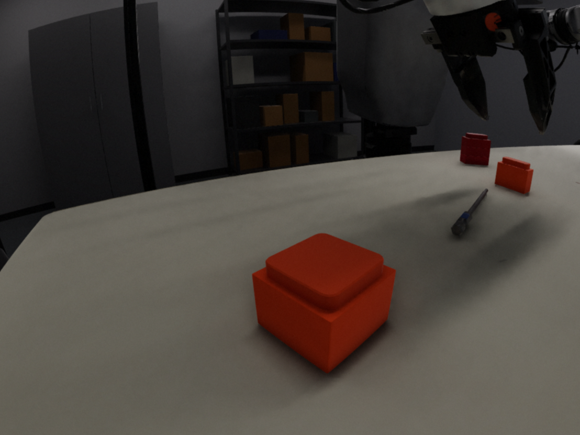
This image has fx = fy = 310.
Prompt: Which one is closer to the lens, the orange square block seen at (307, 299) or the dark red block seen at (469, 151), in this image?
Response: orange square block

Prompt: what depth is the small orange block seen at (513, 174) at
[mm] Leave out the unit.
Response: 215

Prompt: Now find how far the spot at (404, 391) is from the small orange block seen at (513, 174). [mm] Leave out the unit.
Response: 231

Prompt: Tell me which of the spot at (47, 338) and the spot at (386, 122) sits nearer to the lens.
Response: spot at (47, 338)

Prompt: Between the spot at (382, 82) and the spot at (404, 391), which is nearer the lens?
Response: spot at (404, 391)

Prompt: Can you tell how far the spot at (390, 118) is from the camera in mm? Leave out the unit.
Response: 469

